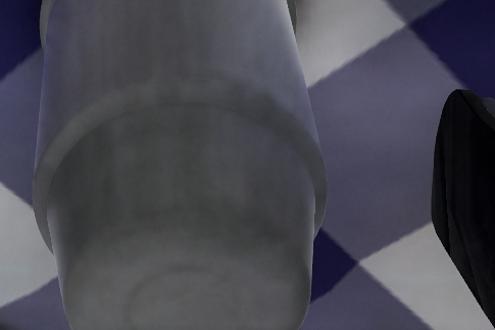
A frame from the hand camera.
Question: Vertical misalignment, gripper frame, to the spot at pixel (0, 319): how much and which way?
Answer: down: 6.5cm

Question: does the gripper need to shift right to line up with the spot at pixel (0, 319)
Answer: nope

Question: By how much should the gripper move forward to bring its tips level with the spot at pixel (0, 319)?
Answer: 4.6cm

